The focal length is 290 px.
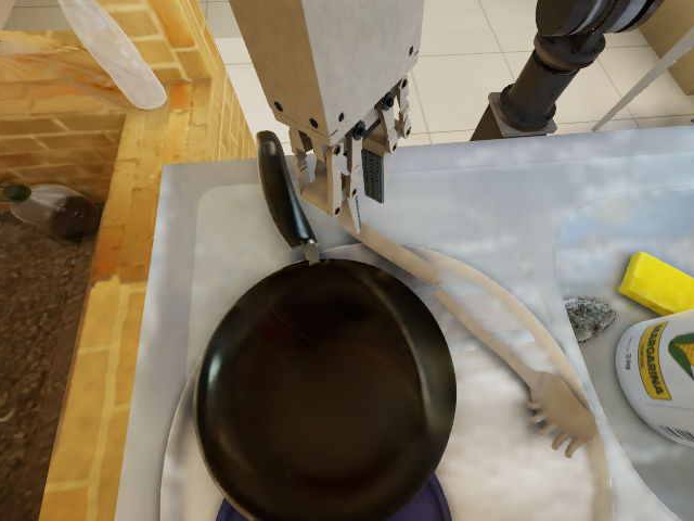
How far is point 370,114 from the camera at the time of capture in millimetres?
172

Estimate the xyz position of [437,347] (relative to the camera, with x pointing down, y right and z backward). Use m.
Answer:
(0.075, 0.079, -0.248)

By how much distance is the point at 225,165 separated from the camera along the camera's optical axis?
0.343 m

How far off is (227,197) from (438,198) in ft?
0.787

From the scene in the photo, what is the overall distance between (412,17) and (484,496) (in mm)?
332

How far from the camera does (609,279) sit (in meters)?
0.429

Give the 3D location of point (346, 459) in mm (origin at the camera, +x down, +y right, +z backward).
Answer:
(156, 0, -229)

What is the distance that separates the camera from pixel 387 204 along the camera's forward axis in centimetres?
33.3

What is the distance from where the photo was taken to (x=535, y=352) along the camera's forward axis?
274 millimetres

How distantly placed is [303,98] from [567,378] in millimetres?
317

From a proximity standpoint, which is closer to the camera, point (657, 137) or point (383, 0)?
point (383, 0)

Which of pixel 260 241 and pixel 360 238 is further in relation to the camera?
pixel 260 241

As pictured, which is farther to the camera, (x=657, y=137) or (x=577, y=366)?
(x=657, y=137)

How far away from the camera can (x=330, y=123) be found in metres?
0.133

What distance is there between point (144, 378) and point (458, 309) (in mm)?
282

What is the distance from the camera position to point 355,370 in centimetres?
25.7

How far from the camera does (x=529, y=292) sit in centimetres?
29.7

